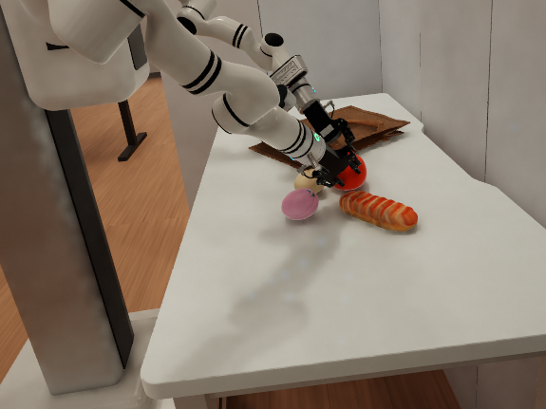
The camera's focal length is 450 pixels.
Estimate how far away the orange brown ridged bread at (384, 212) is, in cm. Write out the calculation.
True span ≈ 14.8 cm
Edges: (339, 198), (416, 223)
Span in pixels = sqrt((416 - 339)^2 + (223 - 198)^2) = 81 px
Depth = focal length * true span / span in pixels = 450 * 14.8 / 81 = 82.2 cm
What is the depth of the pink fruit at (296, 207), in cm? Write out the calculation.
True span ≈ 6.6 cm
Edges: (287, 217), (313, 191)
Span in pixels = sqrt((313 - 287)^2 + (217 - 191)^2) = 37 px
Depth = focal length * true span / span in pixels = 450 * 6.6 / 37 = 80.3 cm
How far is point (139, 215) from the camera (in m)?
2.608
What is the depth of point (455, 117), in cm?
103.9
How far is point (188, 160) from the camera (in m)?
1.789
